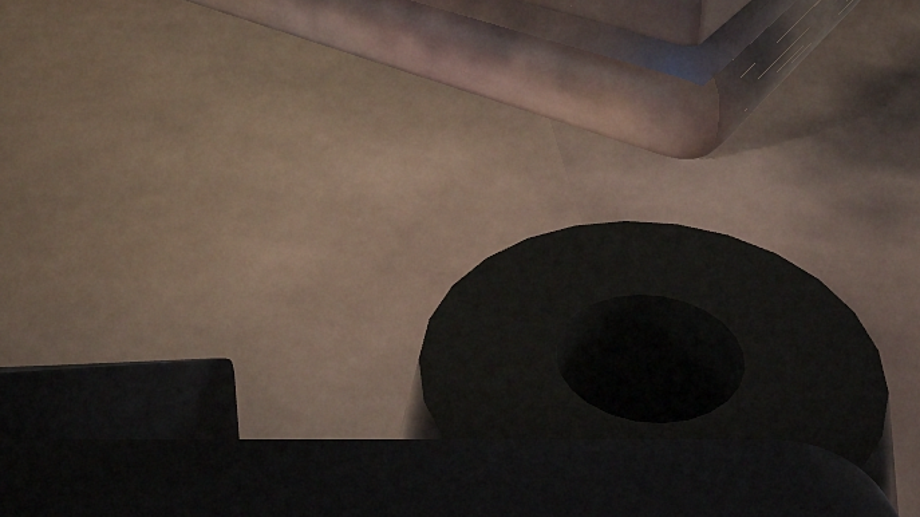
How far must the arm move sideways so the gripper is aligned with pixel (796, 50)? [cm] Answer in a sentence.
The side offset from the fingertips to pixel (796, 50) works out to 5.3 centimetres right.
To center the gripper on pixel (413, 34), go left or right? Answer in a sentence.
In this image, pixel (413, 34) sits on the gripper's left.
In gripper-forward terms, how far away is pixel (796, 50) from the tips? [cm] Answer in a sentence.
The gripper's remaining advance to be level with pixel (796, 50) is 12.8 centimetres.
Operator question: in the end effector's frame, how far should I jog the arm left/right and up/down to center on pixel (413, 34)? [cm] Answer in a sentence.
The sideways and vertical offset from the gripper's axis to pixel (413, 34) is 3.2 centimetres left and 3.1 centimetres up.
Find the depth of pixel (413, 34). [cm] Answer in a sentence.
Relative to the camera, pixel (413, 34) sits at a depth of 24.1 centimetres.
